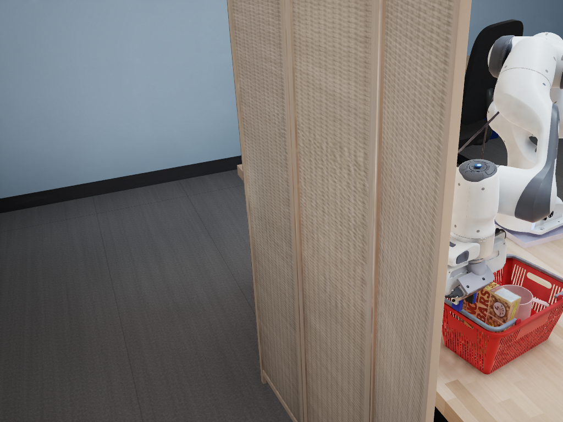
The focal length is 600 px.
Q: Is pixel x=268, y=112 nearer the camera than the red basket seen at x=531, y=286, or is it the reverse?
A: The red basket seen at x=531, y=286, I think.
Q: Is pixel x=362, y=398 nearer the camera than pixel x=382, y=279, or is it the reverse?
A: Pixel x=382, y=279, I think.
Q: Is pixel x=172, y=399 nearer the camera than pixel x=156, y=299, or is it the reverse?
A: Pixel x=172, y=399, I think.
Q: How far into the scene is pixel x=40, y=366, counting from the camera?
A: Maybe 8.4 ft.
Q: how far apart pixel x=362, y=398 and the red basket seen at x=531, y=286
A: Around 1.7 ft.
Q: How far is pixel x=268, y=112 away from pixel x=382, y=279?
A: The distance is about 2.2 ft.
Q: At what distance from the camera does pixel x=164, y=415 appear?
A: About 7.5 ft from the camera.
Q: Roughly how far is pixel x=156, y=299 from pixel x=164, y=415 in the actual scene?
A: Around 2.6 ft, point to point.
